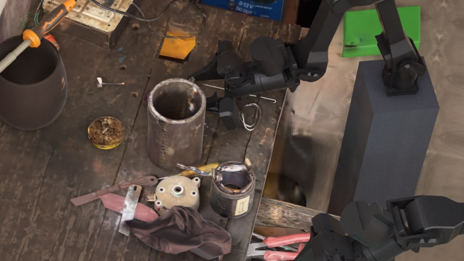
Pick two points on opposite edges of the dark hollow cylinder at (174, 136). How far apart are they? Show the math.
Actual size: about 19.3 cm
Edge pixels: (171, 172), (179, 77)
Apparent size = sqrt((179 - 171)^2 + (172 - 77)^2) = 95 px
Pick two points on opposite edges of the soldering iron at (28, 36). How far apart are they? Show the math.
Actual size: about 3.9 cm
Edge pixels: (23, 31), (38, 46)
Apparent size = sqrt((38 - 23)^2 + (46 - 31)^2) = 21 px
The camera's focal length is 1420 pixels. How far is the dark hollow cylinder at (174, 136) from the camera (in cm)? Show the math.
Depth = focal length * actual size / apparent size = 1420 * 19.3 / 95 = 288.5 cm
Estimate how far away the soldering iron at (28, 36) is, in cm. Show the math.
Depth = focal length * actual size / apparent size = 1420 * 3.9 / 21 = 263.7 cm
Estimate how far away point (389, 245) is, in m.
2.228
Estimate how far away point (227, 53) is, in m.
2.776
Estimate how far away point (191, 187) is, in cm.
272.7
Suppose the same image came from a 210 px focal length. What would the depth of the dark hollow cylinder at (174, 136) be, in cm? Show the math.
Depth = focal length * actual size / apparent size = 210 * 19.3 / 95 = 42.7 cm
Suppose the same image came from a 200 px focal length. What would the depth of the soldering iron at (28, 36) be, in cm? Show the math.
Depth = focal length * actual size / apparent size = 200 * 3.9 / 21 = 37.1 cm
